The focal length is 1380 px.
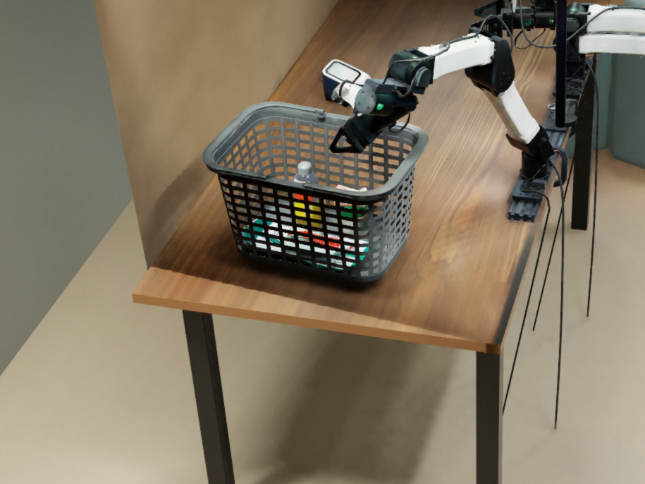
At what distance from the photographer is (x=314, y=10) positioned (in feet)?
13.085

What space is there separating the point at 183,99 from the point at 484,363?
2.996ft

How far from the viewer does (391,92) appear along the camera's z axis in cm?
276.2

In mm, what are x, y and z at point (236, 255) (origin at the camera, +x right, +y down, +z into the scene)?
(-193, 29, 3105)

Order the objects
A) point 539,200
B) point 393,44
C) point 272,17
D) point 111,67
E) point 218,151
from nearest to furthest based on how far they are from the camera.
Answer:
point 111,67
point 218,151
point 539,200
point 272,17
point 393,44

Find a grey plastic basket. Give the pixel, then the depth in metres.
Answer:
[390, 246], 2.942 metres

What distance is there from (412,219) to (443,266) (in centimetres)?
19.9

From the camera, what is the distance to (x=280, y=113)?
121.77 inches

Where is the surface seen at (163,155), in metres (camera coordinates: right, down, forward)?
(-0.355, -0.193, 3.089)

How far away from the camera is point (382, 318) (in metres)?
2.881

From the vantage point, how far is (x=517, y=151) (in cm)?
339.5

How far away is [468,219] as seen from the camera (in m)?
3.162

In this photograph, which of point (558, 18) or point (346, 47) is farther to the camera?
point (346, 47)

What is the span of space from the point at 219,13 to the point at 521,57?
0.942 metres

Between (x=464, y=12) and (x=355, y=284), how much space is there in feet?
4.549

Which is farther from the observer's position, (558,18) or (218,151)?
(558,18)

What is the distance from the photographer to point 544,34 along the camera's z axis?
3906 mm

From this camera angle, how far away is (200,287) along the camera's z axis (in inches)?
118.57
